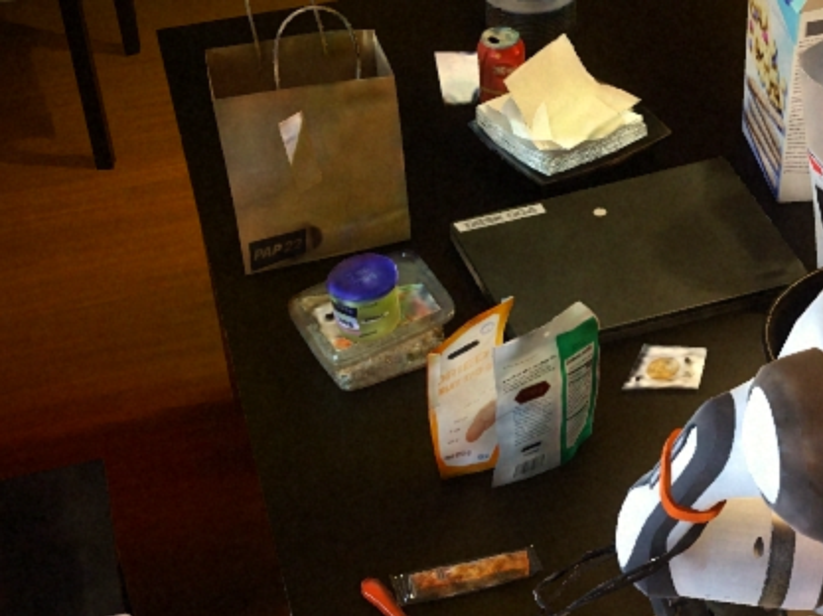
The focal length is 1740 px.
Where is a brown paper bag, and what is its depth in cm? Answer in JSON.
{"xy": [324, 139], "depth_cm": 213.6}
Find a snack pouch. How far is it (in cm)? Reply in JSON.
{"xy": [527, 393], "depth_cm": 184.2}
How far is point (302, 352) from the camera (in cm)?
212.0
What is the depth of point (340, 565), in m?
1.845
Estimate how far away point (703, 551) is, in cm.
133.3
